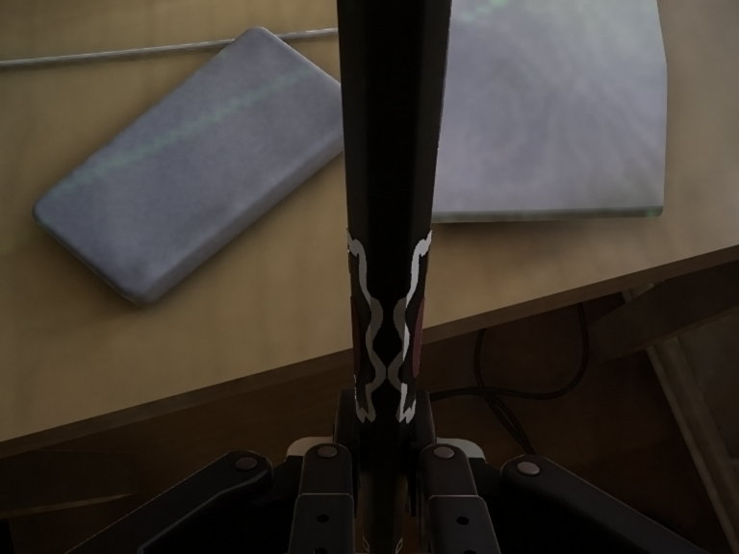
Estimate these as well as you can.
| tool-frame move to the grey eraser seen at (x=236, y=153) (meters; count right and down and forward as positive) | [-0.05, -0.08, 0.04] |
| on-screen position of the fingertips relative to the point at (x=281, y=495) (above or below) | above |
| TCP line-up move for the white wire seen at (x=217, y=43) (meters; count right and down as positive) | [-0.07, -0.12] |
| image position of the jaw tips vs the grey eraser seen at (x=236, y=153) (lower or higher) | lower |
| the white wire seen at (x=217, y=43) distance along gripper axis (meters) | 0.08 |
